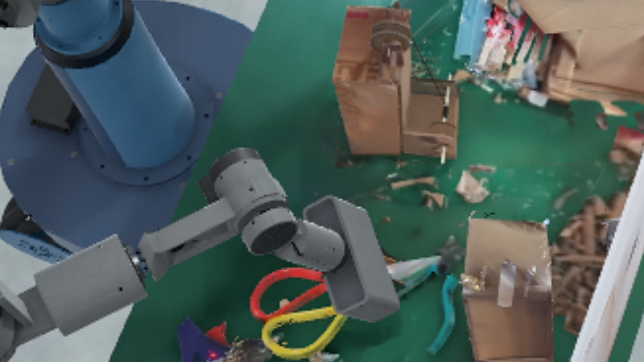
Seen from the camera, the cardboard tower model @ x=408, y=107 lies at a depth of 5.1ft.
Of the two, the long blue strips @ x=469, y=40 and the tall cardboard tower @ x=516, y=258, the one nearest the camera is the tall cardboard tower.
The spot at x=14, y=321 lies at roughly 3.7ft from the camera.
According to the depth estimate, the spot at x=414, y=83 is 5.1ft from the camera.
